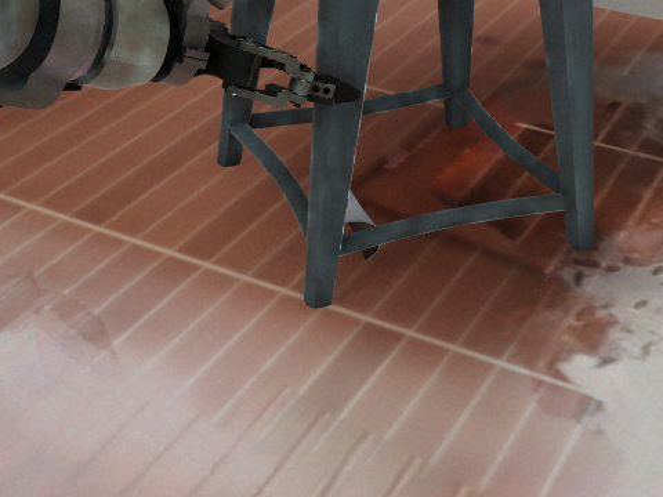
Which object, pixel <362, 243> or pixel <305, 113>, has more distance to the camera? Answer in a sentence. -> Seen from the camera, of pixel <362, 243> and pixel <305, 113> the further one is pixel <305, 113>.
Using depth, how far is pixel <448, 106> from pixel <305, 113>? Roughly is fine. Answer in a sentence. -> From pixel <448, 106> to pixel <305, 113> it is 0.17 metres.
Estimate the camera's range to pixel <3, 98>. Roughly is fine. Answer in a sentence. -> The z-distance from the camera to pixel <3, 98> is 0.73 metres.
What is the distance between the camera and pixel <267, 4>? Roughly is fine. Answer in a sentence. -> Pixel <267, 4> lies at roughly 1.07 metres from the camera.
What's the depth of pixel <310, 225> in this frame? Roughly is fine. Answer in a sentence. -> The camera is separated from pixel <310, 225> by 0.95 metres.
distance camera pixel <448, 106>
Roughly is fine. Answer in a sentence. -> Pixel <448, 106> appears at a camera distance of 1.24 metres.
